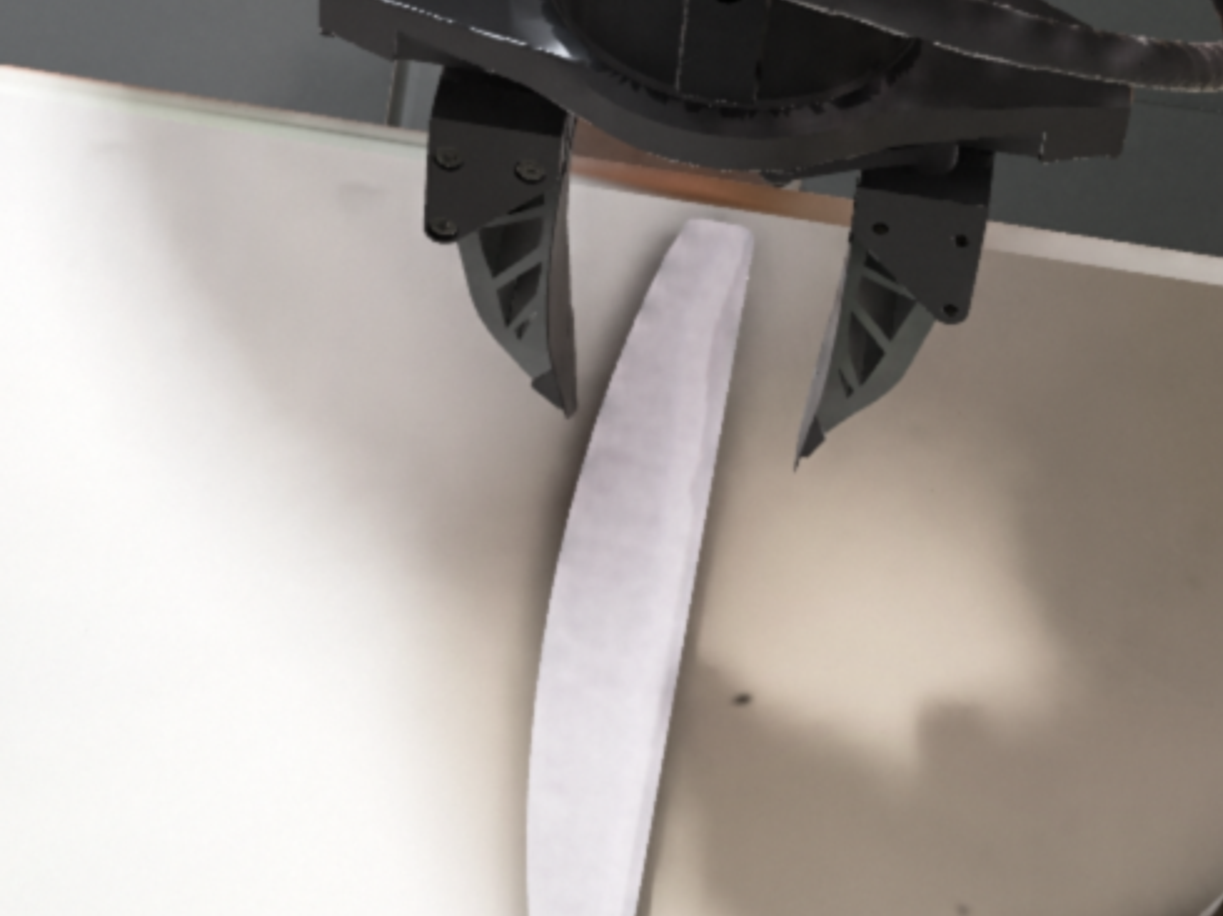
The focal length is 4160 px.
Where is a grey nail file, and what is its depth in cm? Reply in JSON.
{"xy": [590, 712], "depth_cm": 88.1}
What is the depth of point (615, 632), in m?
0.887
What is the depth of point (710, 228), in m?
0.916
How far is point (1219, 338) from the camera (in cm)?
92.6
